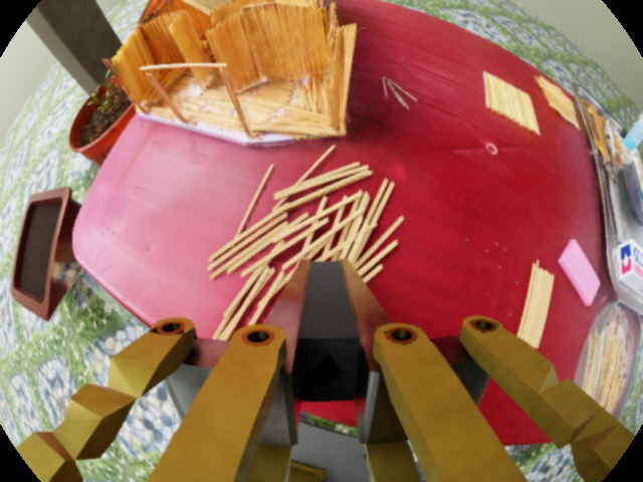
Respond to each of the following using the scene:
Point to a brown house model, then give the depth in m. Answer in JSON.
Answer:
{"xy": [268, 82], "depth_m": 0.170}

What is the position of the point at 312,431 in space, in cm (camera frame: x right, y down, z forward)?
(-2.1, 47.7, 51.6)

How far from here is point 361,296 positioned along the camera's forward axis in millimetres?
73

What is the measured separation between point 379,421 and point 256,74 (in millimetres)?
214

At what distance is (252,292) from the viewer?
0.13 metres

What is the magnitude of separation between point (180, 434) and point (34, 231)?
1.03 metres

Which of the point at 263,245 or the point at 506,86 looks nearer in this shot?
the point at 263,245

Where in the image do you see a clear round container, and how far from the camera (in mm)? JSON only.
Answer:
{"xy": [597, 324], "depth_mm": 114}

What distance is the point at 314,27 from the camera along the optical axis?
0.403 ft

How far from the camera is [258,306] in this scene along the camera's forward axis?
0.13 m

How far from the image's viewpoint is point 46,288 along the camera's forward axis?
0.37m

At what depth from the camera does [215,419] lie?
0.02m

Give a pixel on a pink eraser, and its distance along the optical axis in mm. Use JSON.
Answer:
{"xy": [586, 280], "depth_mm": 128}

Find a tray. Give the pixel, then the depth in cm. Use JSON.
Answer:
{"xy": [609, 239], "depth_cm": 12.0}

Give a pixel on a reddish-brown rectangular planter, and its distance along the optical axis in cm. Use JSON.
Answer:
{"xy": [35, 269], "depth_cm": 42.2}

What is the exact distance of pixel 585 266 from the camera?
13.1 centimetres

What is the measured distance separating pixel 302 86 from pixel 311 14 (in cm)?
6.0

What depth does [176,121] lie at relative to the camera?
16.5 cm

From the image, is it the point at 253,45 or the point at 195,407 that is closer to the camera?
the point at 195,407

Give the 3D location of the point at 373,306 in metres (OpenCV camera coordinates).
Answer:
(0.014, 0.018, 0.066)

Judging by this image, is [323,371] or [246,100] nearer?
[323,371]

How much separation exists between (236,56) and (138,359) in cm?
18.4
